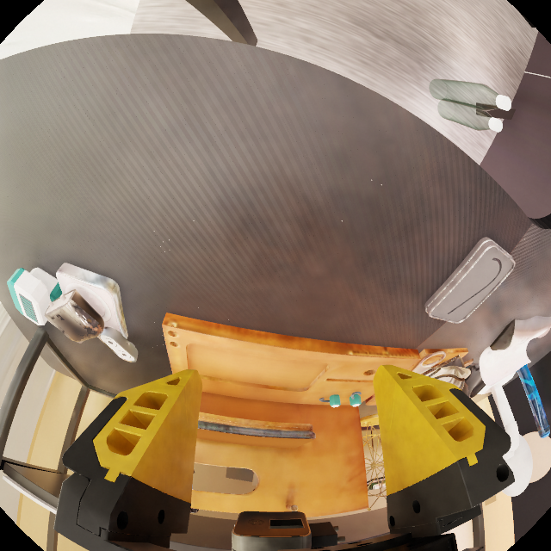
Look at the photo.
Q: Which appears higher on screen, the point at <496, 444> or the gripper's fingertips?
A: the gripper's fingertips
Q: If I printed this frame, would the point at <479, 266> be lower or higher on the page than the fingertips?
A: higher
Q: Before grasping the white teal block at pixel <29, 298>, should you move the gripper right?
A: nope
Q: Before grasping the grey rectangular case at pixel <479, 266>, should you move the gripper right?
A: yep
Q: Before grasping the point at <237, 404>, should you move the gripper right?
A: nope
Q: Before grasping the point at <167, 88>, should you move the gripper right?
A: nope
